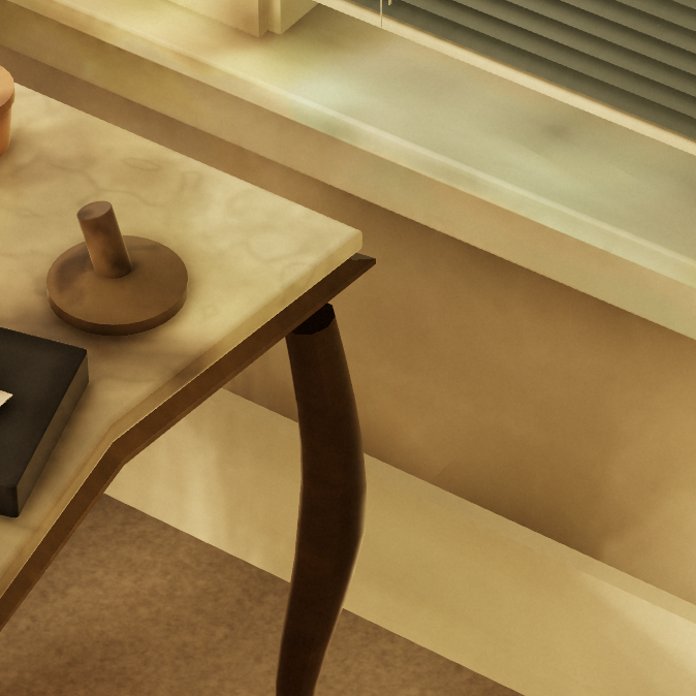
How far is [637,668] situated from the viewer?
334.7 cm

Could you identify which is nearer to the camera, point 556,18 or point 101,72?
point 556,18

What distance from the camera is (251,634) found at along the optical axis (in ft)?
11.510

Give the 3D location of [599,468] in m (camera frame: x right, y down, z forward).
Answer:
(0.198, 0.095, 3.269)

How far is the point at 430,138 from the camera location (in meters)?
3.092

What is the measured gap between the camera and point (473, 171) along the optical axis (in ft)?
10.051

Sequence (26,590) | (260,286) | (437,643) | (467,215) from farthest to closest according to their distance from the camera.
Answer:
(437,643), (467,215), (260,286), (26,590)

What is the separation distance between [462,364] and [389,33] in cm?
28.1

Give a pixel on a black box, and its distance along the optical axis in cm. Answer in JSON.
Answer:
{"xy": [0, 456], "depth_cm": 274.6}

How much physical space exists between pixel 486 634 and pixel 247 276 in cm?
60.8

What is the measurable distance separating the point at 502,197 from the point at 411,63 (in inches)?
6.46

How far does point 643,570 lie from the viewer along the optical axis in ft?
10.842

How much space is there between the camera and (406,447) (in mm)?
3395

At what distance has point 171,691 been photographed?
345.7 centimetres

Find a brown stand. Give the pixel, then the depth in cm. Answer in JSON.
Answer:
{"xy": [126, 275], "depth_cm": 290.3}

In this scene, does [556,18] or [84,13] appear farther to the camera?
[84,13]

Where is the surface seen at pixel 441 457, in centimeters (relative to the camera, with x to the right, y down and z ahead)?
(7.6, 8.9, 337.6)

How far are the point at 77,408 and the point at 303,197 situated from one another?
20.54 inches

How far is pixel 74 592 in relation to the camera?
11.642ft
